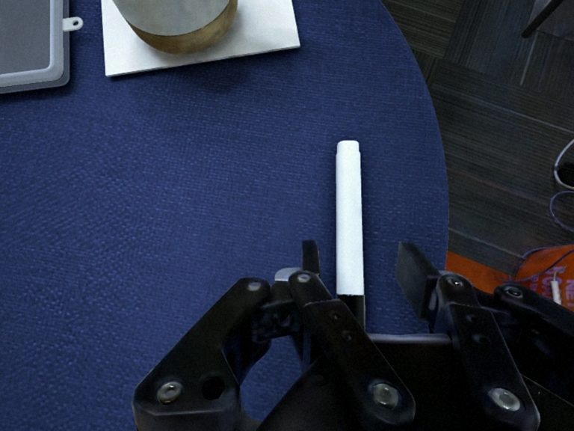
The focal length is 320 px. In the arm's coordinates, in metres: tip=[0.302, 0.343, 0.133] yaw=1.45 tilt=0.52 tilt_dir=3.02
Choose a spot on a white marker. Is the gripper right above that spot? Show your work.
White marker: pixel (344, 270)
Spot straight below the gripper: (344, 259)
Gap right in the picture ≈ 0.000 m
Gap up in the picture ≈ -0.007 m
Picture right, in the arm's axes = (cos(yaw), sin(yaw)) = (cos(1.45), sin(1.45)) = (0.121, 0.993)
Picture up, in the arm's axes = (-sin(yaw), cos(yaw)) = (-0.993, 0.121)
Move = gap right × picture right + gap up × picture up = 0.000 × (0.121, 0.993) + (-0.007) × (-0.993, 0.121) = (0.007, -0.001) m
Target = tip + move = (0.302, 0.343) + (0.007, -0.001) = (0.309, 0.342) m
Distance to move = √(0.007² + (-0.001)²) = 0.007 m
Lined up (within 0.02 m)? 0.007 < 0.02, so yes
